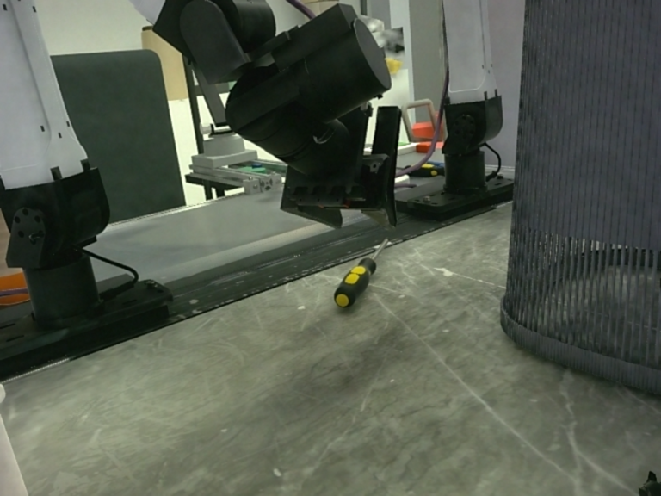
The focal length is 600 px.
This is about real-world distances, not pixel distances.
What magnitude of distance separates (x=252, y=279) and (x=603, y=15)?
1.560 feet

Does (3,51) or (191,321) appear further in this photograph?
(191,321)

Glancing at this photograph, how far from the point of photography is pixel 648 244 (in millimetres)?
409

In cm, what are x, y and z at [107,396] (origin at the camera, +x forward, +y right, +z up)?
(50.1, -18.6, -12.4)

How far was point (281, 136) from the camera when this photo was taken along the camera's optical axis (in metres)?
0.46

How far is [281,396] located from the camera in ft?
1.55

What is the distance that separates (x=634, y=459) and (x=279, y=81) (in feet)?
1.13

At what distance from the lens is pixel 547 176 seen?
0.46 m

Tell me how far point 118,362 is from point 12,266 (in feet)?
0.44

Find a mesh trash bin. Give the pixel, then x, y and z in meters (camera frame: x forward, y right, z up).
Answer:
(600, 63), at (0.408, 0.183, 0.125)

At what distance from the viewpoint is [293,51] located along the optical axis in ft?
1.44

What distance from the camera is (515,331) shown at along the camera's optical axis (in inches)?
20.14

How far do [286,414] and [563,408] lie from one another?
0.651ft

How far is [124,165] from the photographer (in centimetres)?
181.2

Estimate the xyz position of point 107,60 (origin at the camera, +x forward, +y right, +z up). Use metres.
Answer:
(1.733, -0.644, 0.540)

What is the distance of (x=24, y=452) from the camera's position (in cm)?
43.6

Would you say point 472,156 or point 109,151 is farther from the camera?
point 109,151

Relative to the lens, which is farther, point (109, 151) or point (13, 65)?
point (109, 151)
